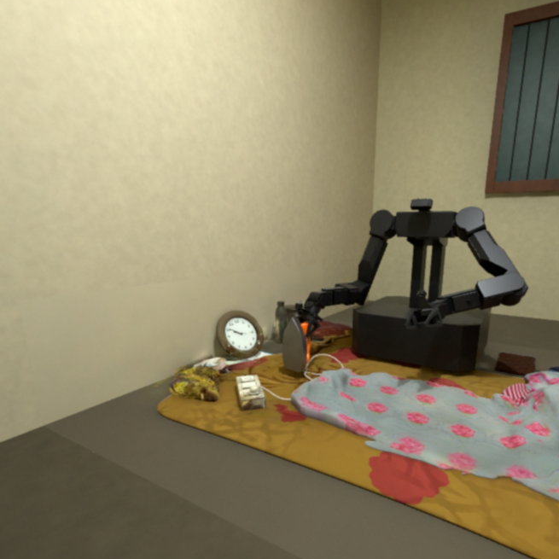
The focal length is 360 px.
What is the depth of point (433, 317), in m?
1.32
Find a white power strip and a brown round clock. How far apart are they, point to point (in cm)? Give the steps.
White power strip: at (246, 398), depth ≈ 126.1 cm
Brown round clock: at (241, 329), depth ≈ 181.4 cm
Gap in the image plane ≈ 27.4 cm
Depth gap = 181.4 − 126.1 = 55.3 cm
Total distance = √(gap in the image plane² + depth gap²) = √(27.4² + 55.3²) = 61.7 cm
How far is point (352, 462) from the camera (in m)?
0.99
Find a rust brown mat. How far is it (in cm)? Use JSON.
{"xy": [527, 365], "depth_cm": 174.1}
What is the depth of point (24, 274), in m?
1.07
